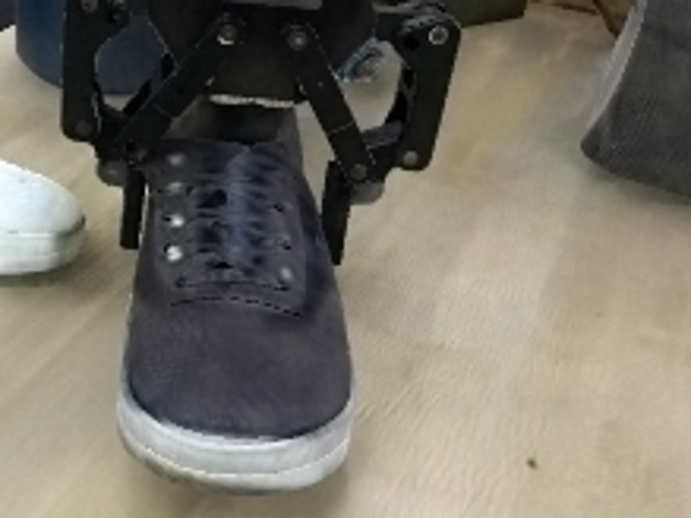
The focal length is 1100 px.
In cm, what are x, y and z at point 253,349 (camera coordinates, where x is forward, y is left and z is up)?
(36.3, 3.1, -2.9)

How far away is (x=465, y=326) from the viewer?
0.518 metres

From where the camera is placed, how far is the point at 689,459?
18.30 inches

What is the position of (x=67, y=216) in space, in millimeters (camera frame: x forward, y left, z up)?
(480, 124, 19)

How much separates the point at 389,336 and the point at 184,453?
0.610 feet

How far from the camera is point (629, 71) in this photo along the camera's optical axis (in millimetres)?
658

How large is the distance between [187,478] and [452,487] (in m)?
0.126

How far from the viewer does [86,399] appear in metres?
0.425

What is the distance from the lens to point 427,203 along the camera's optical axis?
61.7 centimetres

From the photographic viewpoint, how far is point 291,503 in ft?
1.311

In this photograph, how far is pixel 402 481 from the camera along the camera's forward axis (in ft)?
1.381

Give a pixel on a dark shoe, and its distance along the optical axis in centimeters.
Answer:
(206, 383), 34.1 centimeters

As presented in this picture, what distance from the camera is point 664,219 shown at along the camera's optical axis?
2.120 ft
